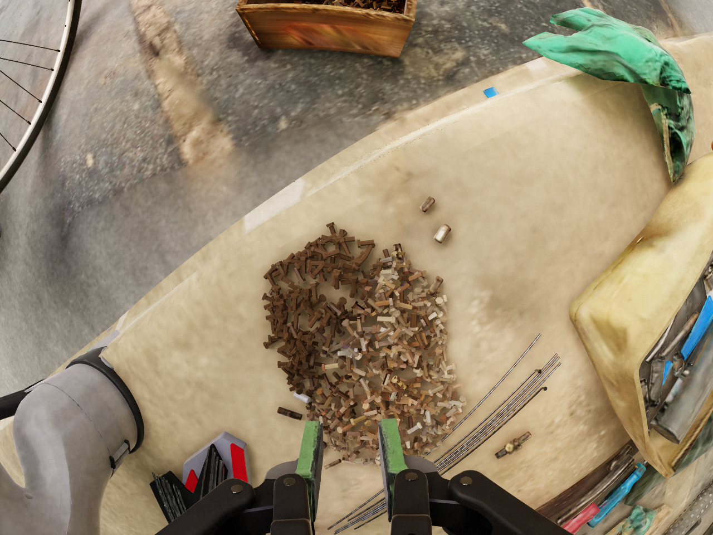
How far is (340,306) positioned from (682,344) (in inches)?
14.86

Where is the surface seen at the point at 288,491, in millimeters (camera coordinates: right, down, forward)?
(-23, 76, 90)

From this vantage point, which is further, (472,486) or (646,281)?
(646,281)

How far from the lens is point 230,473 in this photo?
24.3 centimetres

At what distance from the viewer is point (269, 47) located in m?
0.328

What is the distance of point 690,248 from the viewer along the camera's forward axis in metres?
0.153

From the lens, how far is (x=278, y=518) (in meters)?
0.077

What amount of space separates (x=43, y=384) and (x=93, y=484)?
10.5cm

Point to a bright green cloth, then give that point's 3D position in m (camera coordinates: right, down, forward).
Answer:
[618, 53], at (0.233, -0.190, 0.174)

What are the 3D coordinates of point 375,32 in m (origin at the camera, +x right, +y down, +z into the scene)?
(0.021, -0.253, 0.283)

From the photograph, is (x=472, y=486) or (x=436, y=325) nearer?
(x=472, y=486)

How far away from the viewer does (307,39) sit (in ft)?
1.017

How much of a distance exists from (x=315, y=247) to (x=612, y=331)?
233mm

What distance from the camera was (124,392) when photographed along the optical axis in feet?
0.786

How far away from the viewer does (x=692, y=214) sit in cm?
16.2

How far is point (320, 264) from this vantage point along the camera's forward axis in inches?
8.91

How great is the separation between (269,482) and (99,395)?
23.4 cm

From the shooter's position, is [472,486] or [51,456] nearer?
[472,486]
